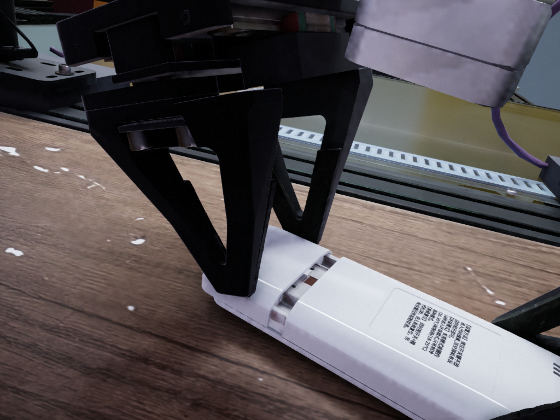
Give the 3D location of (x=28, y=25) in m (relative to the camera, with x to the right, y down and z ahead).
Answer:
(-0.477, -0.350, 0.809)

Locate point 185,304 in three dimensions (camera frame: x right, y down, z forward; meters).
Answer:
(-0.039, 0.039, 0.175)

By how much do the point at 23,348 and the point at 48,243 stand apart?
0.067 metres

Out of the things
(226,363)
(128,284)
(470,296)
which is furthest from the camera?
(470,296)

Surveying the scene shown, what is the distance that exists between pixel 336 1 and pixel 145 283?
0.136 m

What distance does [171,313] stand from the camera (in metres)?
0.169

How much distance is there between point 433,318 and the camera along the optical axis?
0.524 feet

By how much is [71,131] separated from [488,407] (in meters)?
0.330

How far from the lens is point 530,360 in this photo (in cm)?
14.8

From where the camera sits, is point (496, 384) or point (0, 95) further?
point (0, 95)

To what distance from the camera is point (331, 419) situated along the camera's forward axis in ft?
0.448

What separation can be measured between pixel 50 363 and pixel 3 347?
0.70 inches

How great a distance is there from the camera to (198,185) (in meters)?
0.281

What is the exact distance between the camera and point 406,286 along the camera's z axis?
0.176 metres

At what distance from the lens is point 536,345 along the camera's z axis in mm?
158

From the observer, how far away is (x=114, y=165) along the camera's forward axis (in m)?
0.289

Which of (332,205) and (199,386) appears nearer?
(199,386)

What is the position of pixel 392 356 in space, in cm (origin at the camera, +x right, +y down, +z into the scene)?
(3.7, 4.8, 14.0)

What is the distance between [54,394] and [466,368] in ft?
0.427

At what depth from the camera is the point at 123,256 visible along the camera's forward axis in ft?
0.650

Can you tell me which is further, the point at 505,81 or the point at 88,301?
the point at 88,301

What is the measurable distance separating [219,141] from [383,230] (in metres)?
0.168

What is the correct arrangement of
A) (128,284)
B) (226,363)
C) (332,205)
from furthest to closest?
1. (332,205)
2. (128,284)
3. (226,363)
